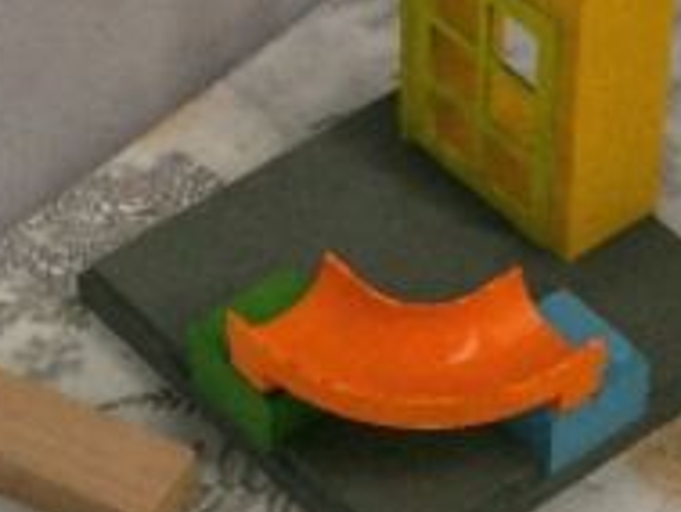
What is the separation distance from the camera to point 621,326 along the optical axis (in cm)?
91.2

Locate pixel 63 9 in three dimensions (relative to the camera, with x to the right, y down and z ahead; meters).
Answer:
(-0.071, -0.063, 0.943)

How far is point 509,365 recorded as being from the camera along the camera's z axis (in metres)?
0.874

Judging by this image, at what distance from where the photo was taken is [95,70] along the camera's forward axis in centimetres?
96.8

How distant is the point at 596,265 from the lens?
36.48 inches

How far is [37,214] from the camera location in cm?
96.0

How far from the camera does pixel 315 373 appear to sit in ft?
2.856

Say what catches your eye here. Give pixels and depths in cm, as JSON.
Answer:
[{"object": "wooden block", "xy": [88, 477], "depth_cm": 87.7}, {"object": "orange curved toy", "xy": [340, 329], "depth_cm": 87.9}, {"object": "green block", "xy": [250, 405], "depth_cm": 88.4}, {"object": "light blue block", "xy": [567, 315], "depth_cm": 88.8}]

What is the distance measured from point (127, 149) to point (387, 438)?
134mm

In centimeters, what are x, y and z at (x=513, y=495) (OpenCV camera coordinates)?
(4.2, 5.8, 88.0)

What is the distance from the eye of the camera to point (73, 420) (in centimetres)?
89.0

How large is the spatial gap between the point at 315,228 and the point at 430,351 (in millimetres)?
75

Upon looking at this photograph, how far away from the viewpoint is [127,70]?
98.0 centimetres

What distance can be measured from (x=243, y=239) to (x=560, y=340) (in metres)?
0.098

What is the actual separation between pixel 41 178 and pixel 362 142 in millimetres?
87
